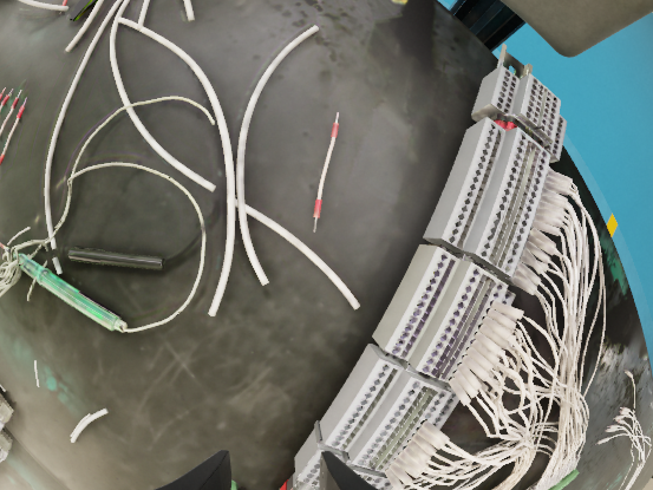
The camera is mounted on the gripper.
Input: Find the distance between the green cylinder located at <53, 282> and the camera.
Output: around 17.2 centimetres
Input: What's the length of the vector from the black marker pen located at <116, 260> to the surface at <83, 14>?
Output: around 22.8 centimetres
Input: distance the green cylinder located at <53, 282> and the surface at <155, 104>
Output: around 15.1 centimetres
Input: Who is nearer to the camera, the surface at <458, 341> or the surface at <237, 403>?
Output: the surface at <458, 341>
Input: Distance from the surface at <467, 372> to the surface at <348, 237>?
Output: around 11.3 centimetres
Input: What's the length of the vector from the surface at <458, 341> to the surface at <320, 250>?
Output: around 10.4 centimetres
